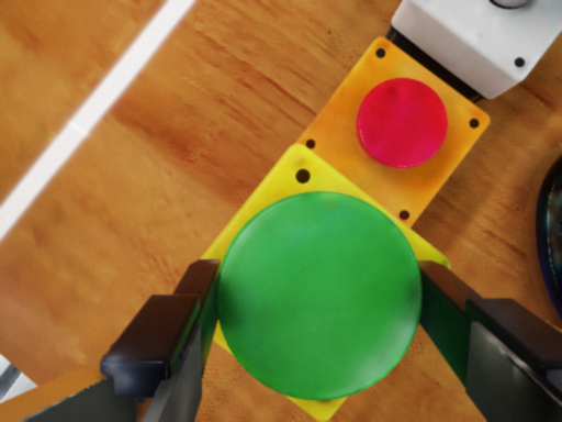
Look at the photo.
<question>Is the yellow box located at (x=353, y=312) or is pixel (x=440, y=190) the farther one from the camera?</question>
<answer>pixel (x=440, y=190)</answer>
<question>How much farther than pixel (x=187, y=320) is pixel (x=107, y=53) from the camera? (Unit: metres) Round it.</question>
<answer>about 0.18 metres</answer>
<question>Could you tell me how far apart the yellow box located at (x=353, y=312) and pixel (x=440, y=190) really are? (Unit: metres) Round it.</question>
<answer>about 0.18 metres</answer>
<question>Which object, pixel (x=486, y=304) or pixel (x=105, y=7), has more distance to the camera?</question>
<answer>pixel (x=105, y=7)</answer>
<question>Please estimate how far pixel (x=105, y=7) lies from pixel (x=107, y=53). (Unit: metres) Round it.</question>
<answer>about 0.03 metres</answer>
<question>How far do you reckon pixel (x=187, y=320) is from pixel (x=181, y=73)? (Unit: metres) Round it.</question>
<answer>about 0.22 metres</answer>
